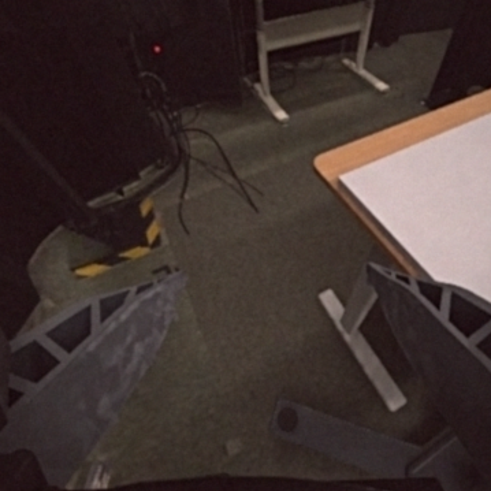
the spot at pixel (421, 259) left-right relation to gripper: right
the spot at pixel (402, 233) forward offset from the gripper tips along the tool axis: 29 cm
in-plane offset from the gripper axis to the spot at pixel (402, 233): 19 cm to the right, 7 cm down
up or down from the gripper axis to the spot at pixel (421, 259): down
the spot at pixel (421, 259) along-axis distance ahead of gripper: 25 cm
